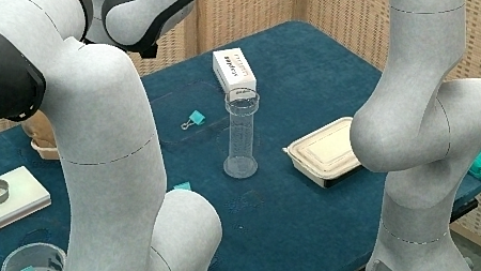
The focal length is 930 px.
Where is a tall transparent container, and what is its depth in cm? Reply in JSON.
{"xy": [248, 105], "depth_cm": 177.7}
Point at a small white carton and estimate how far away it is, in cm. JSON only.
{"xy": [234, 73], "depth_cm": 202.4}
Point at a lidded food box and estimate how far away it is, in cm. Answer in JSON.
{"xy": [331, 182], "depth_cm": 177.4}
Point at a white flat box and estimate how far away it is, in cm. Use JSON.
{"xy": [26, 197], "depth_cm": 168.9}
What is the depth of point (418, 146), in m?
1.33
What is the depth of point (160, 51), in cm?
245.5
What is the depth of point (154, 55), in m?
1.59
